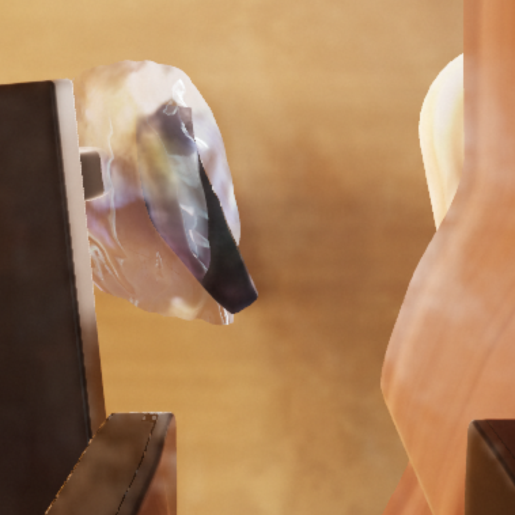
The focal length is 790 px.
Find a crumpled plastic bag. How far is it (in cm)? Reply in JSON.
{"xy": [175, 189], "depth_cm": 40.3}
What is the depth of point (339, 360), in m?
0.480
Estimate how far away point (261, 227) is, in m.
0.463
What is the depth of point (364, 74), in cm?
44.6
